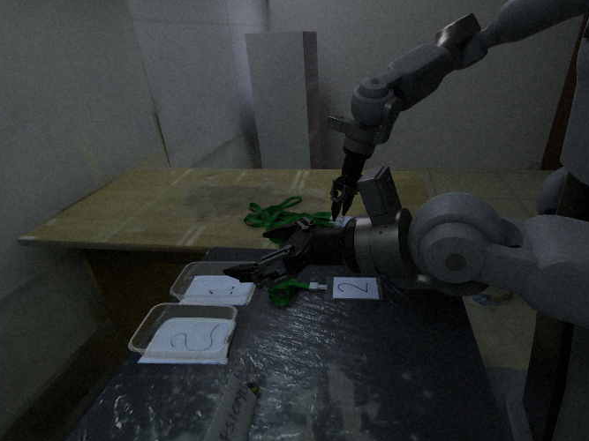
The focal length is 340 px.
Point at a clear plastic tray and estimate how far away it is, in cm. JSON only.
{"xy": [207, 326], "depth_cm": 65.2}
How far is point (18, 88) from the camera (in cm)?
99.2
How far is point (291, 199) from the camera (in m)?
1.144
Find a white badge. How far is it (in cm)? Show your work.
Position in the image: (344, 284)
Opposite edges: (309, 287), (381, 288)
Apparent size = sqrt((381 - 309)**2 + (288 - 287)**2) = 72 px
Physical size ~ 15.3 cm
Distance = focal length * physical size / apparent size = 340 * 15.3 / 72 = 72.2 cm
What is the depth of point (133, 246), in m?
0.942
